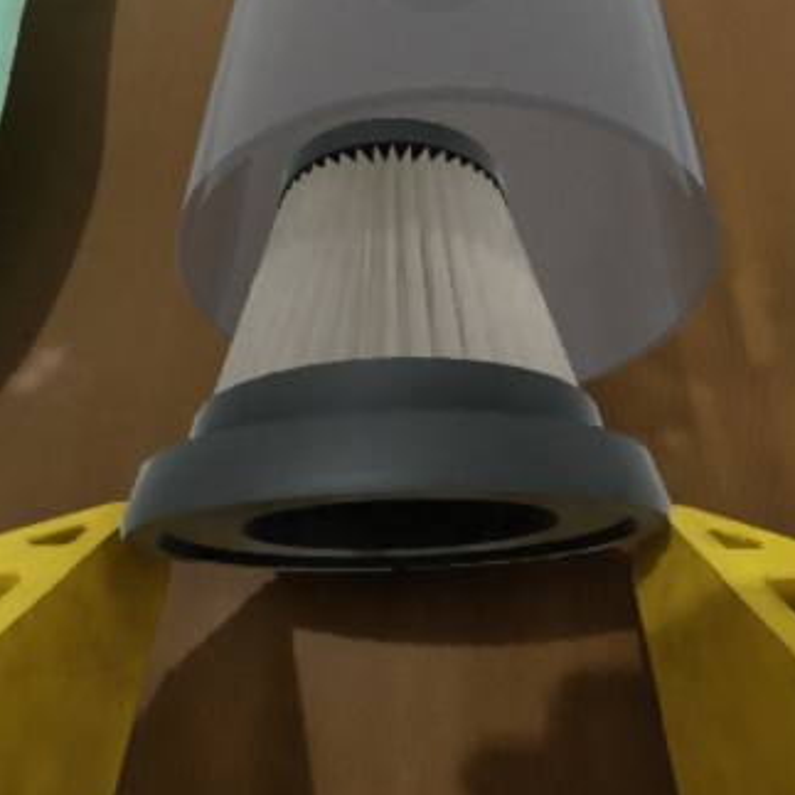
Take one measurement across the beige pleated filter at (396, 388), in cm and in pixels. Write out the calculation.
True size ≈ 7.5 cm
Opposite edges: (396, 118), (396, 567)
Size in the image = 567 - 118 = 449 px
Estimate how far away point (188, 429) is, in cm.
14.2
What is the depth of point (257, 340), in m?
0.084
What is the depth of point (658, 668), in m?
0.092
